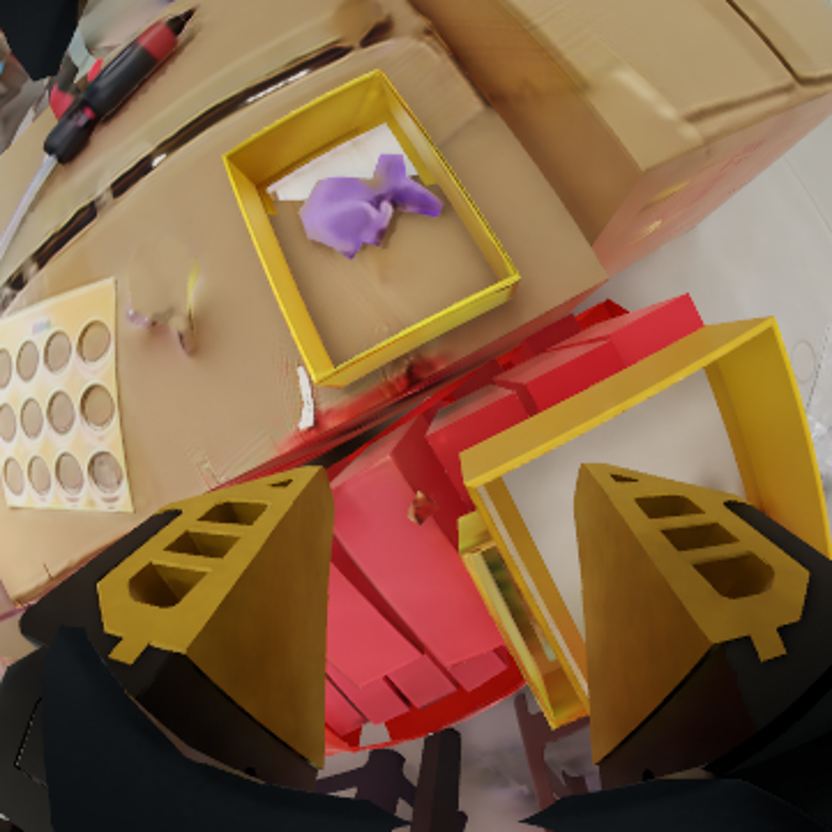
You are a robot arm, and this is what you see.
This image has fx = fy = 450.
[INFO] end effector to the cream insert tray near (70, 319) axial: 206 mm
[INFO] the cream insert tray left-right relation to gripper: left
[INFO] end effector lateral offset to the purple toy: 61 mm left
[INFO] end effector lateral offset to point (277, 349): 118 mm left
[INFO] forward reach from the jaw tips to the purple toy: 216 mm
